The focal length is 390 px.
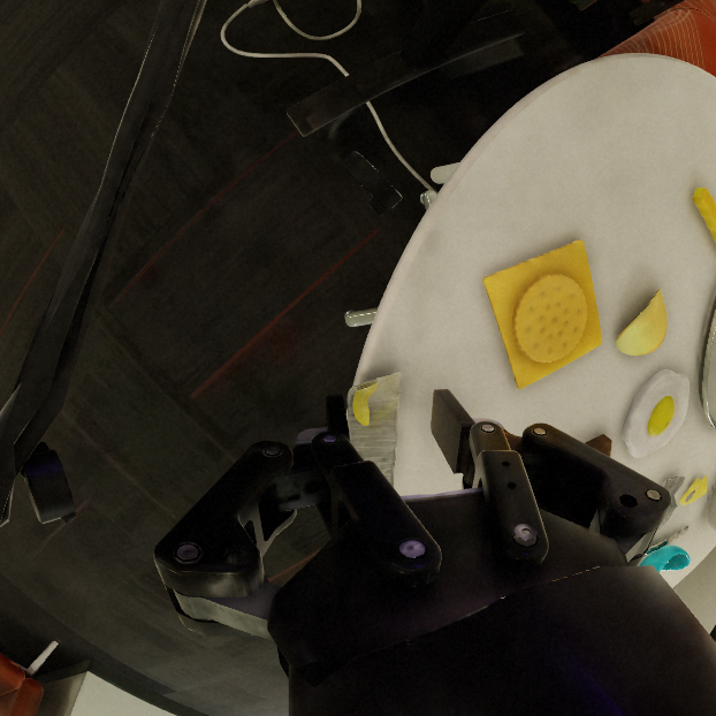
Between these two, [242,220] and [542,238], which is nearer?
[542,238]

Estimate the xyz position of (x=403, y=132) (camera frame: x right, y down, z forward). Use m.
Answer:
(0.113, -0.520, 0.794)

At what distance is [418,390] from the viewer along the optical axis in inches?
7.72

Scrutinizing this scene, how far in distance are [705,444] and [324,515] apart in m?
0.360

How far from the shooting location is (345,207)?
837 mm

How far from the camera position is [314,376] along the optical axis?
955 mm

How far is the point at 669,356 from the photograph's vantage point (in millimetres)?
213

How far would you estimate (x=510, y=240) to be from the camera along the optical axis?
17.6cm

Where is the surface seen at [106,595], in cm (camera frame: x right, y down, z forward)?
(-102.7, 100.9, 116.5)

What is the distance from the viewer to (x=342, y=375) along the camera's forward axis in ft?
3.157

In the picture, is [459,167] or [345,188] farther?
[345,188]

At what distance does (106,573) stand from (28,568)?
50.1 centimetres

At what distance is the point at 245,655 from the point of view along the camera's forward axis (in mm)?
1341

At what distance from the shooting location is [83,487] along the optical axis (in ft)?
3.253

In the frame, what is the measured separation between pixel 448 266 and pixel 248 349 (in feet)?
2.624

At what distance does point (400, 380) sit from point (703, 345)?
0.244 m

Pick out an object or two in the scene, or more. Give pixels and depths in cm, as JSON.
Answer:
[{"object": "yellow toy cheese slice", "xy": [497, 288], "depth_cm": 18.0}, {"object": "toy fried egg", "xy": [656, 419], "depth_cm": 21.4}, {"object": "yellow toy fry", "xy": [714, 218], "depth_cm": 17.2}, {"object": "toy food", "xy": [644, 334], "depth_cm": 19.3}, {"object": "round toy cracker", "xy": [539, 337], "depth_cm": 18.6}]

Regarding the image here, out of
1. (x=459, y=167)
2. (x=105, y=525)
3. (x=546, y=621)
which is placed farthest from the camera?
(x=105, y=525)
